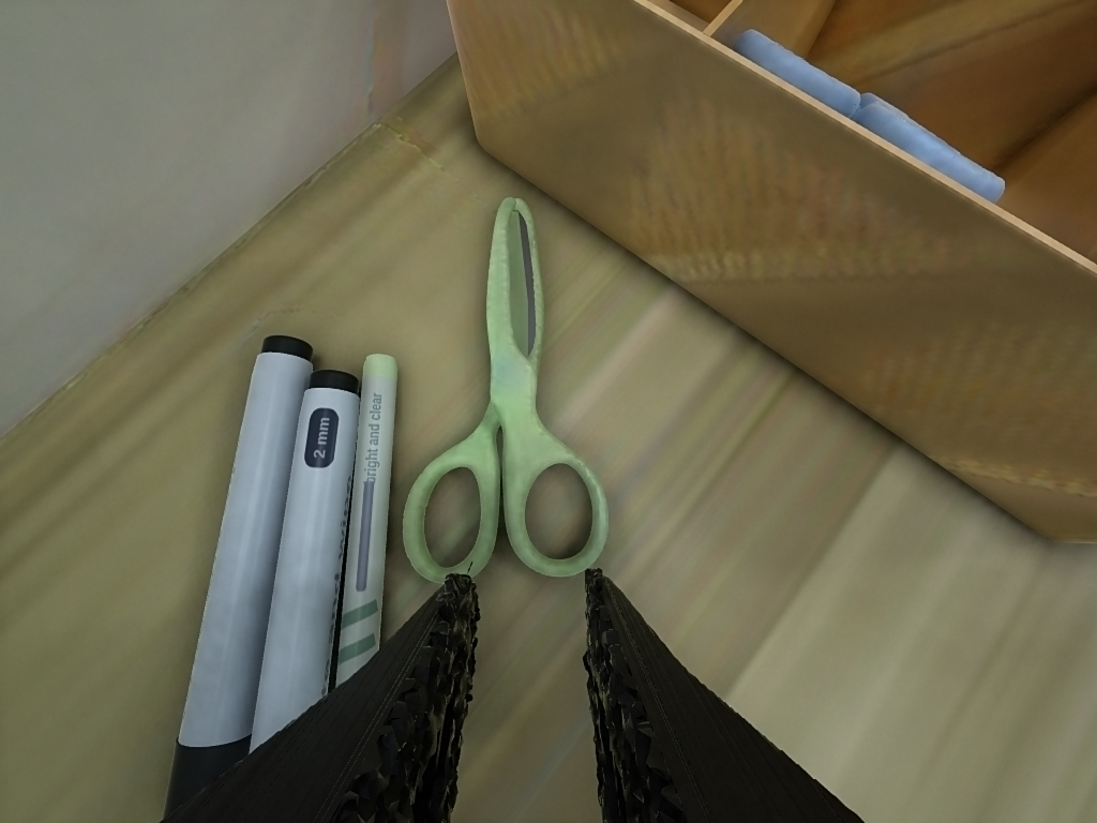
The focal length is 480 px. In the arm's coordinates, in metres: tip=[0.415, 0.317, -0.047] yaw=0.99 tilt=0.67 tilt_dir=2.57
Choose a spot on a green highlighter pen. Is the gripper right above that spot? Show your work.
Green highlighter pen: at (363, 596)
Spot straight below the gripper: (535, 579)
Error right in the image ~ -0.047 m
Error up in the image ~ -0.003 m
Image right, in the arm's axes = (cos(yaw), sin(yaw)) = (cos(0.99), sin(0.99)) = (0.549, 0.836)
Image up, in the arm's axes = (-sin(yaw), cos(yaw)) = (-0.836, 0.549)
Move = error right * image right + error up * image up = -0.047 * (0.549, 0.836) + (-0.003) * (-0.836, 0.549) = (-0.023, -0.041) m
Goal = tip + move = (0.415, 0.317) + (-0.023, -0.041) = (0.392, 0.276) m
Length of the move = sqrt((-0.023)**2 + (-0.041)**2) = 0.047 m
Lined up (within 0.02 m)? 0.047 >= 0.02, so no
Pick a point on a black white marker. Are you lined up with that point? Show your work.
Black white marker: at (301, 660)
Spot straight below the gripper: (535, 579)
Error right in the image ~ -0.060 m
Error up in the image ~ -0.018 m
Image right, in the arm's axes = (cos(yaw), sin(yaw)) = (cos(0.99), sin(0.99)) = (0.549, 0.836)
Image up, in the arm's axes = (-sin(yaw), cos(yaw)) = (-0.836, 0.549)
Move = error right * image right + error up * image up = -0.060 * (0.549, 0.836) + (-0.018) * (-0.836, 0.549) = (-0.018, -0.060) m
Goal = tip + move = (0.415, 0.317) + (-0.018, -0.060) = (0.397, 0.257) m
Length of the move = sqrt((-0.018)**2 + (-0.060)**2) = 0.063 m
Lined up (within 0.02 m)? 0.063 >= 0.02, so no
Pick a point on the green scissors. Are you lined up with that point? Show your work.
Green scissors: at (507, 279)
Spot straight below the gripper: (535, 579)
Error right in the image ~ -0.010 m
Error up in the image ~ 0.095 m
Image right, in the arm's axes = (cos(yaw), sin(yaw)) = (cos(0.99), sin(0.99)) = (0.549, 0.836)
Image up, in the arm's axes = (-sin(yaw), cos(yaw)) = (-0.836, 0.549)
Move = error right * image right + error up * image up = -0.010 * (0.549, 0.836) + 0.095 * (-0.836, 0.549) = (-0.085, 0.044) m
Goal = tip + move = (0.415, 0.317) + (-0.085, 0.044) = (0.330, 0.361) m
Length of the move = sqrt((-0.085)**2 + 0.044**2) = 0.096 m
Lined up (within 0.02 m)? 0.096 >= 0.02, so no
